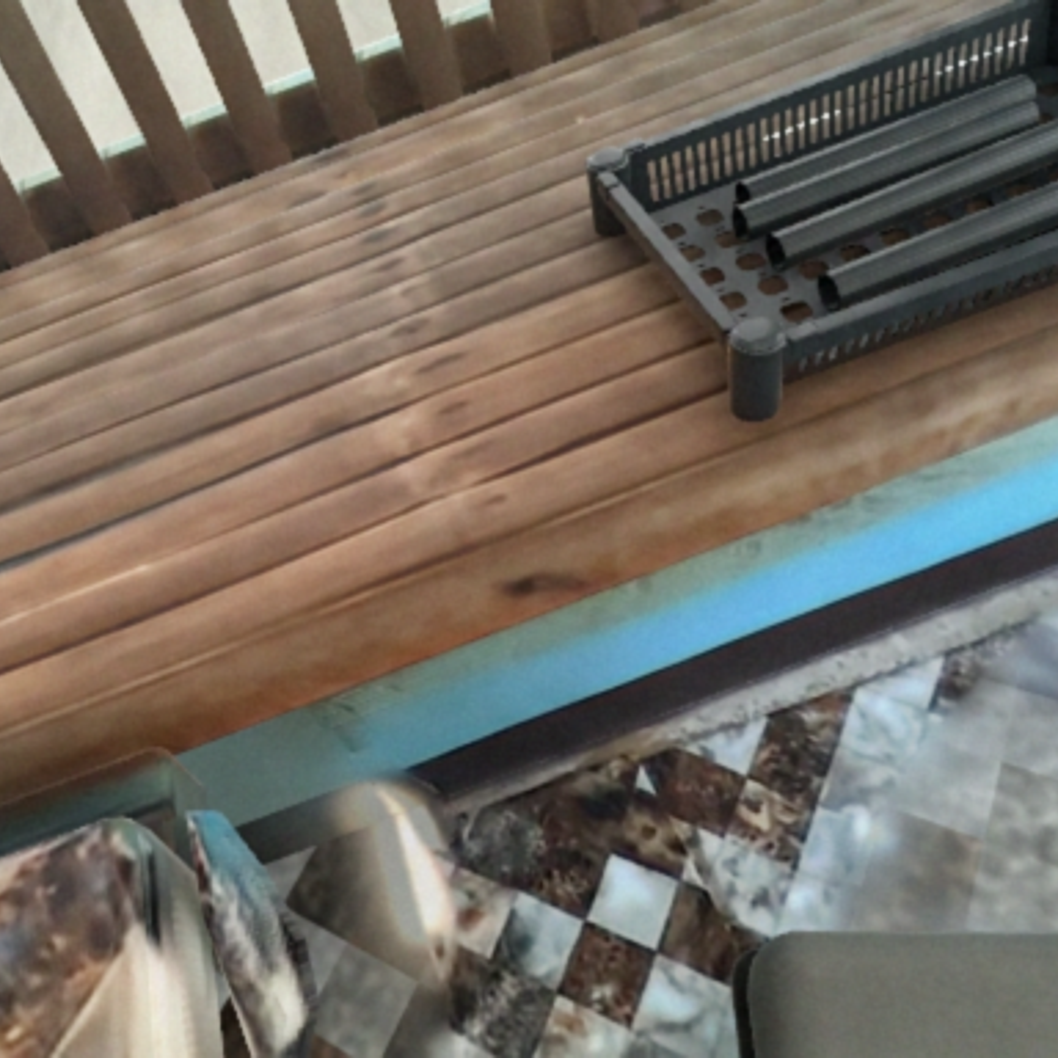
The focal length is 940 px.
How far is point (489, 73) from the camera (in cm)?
60.7
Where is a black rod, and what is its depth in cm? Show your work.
Pixel: (770, 185)
Opposite edges: (735, 190), (1034, 85)
Span in the image = √((1034 − 735)² + (190 − 85)²) = 317 px
True span ≈ 14.3 cm
Distance from the camera = focal length × true span / span in the image = 940 × 14.3 / 317 = 42.4 cm
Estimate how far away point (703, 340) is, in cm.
42.0
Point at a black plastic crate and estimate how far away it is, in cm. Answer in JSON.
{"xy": [624, 169], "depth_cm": 44.9}
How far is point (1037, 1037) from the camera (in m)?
0.550
